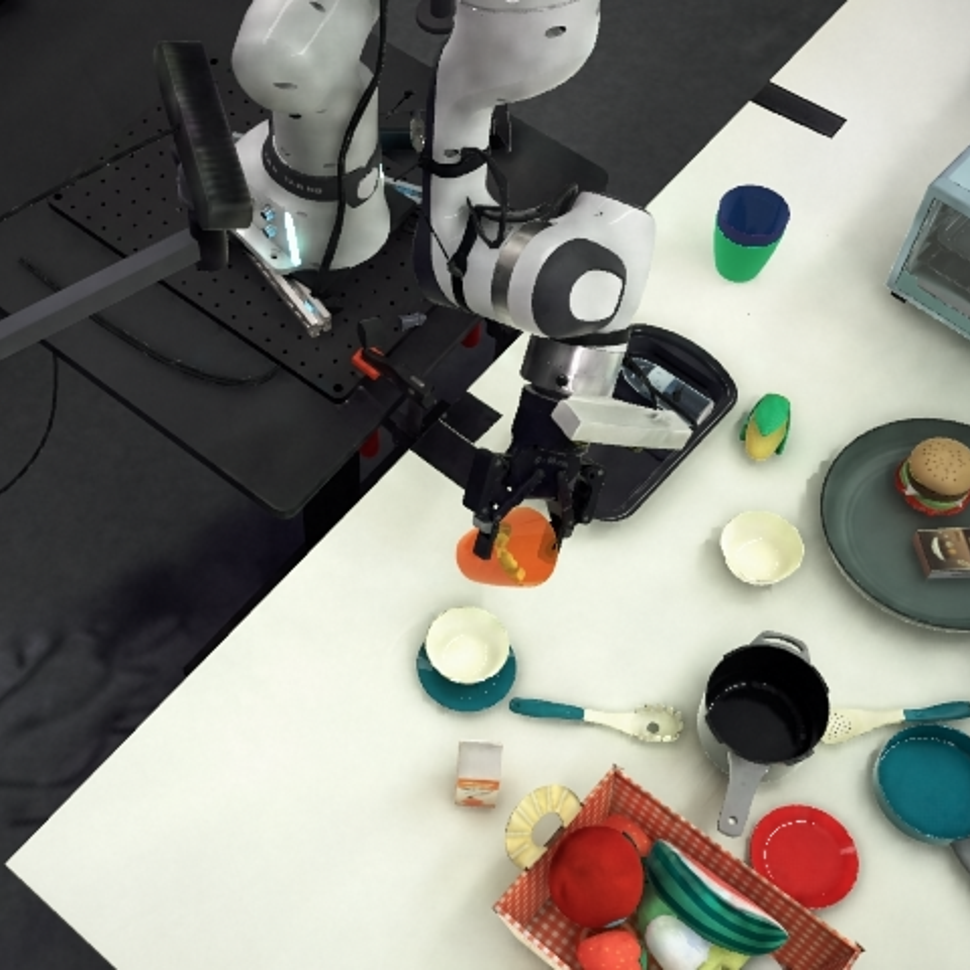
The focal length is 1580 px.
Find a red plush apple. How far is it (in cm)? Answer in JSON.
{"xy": [605, 857], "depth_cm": 136.9}
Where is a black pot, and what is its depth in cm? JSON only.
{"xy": [779, 708], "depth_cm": 153.8}
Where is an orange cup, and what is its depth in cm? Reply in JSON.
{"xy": [530, 536], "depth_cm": 154.2}
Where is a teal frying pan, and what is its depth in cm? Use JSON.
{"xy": [936, 803], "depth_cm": 149.5}
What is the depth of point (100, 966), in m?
2.227
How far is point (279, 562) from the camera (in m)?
2.545
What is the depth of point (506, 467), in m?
1.454
